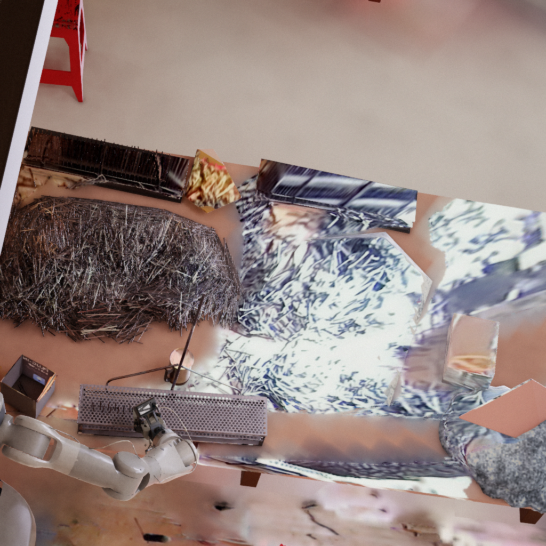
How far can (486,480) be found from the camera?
4.279 metres

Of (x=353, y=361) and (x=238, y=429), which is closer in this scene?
(x=238, y=429)

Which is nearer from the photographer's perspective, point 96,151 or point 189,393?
point 189,393

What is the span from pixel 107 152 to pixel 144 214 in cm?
28.0

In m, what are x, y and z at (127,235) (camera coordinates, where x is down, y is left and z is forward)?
(-0.129, 0.507, 4.521)

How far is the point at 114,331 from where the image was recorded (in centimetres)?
437.4

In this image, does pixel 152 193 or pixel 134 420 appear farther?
pixel 152 193

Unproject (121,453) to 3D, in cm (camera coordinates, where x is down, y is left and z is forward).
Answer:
(50.6, 42.4, 362.9)

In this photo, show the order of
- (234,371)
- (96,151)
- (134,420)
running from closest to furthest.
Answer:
(134,420) → (234,371) → (96,151)

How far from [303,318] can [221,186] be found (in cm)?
58.8

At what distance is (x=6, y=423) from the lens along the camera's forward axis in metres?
3.516

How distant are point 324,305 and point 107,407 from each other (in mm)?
891

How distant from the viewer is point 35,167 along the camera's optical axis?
4688 mm

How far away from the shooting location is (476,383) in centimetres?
443.7

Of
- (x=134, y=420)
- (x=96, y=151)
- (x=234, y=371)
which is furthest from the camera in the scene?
(x=96, y=151)

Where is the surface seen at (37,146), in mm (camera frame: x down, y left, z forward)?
(-452, 843, 4638)

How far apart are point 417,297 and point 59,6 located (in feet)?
6.366

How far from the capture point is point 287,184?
4.760 m

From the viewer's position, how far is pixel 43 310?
169.11 inches

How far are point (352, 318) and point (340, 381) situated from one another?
0.251 meters

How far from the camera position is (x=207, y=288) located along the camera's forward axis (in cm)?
445.3

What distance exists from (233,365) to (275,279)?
375 mm

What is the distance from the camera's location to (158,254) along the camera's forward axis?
4475 mm
